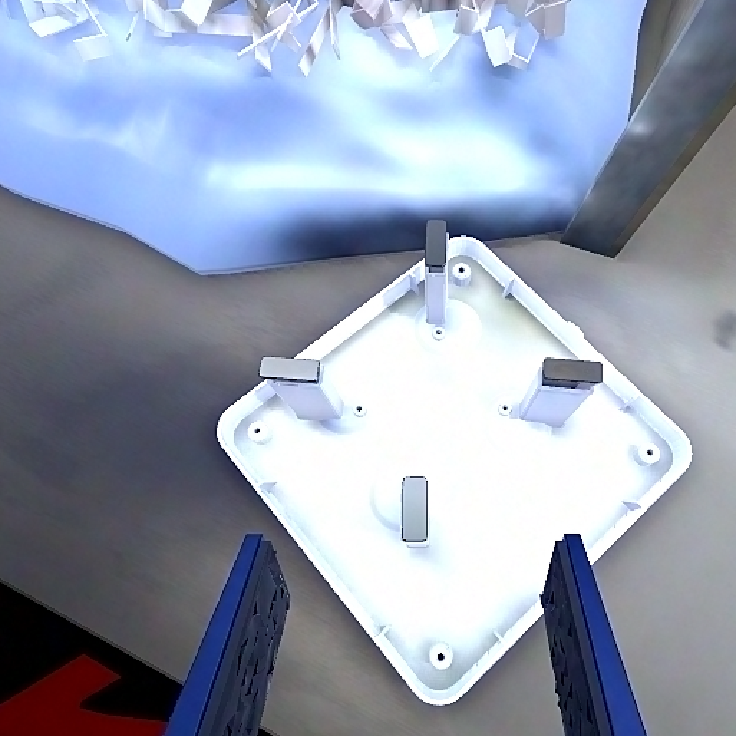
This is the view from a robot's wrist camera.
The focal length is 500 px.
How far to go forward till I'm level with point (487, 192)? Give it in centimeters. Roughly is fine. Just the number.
18

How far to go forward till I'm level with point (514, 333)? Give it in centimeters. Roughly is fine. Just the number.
13

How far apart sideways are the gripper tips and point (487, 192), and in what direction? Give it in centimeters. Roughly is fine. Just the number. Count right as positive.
3

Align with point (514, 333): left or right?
right

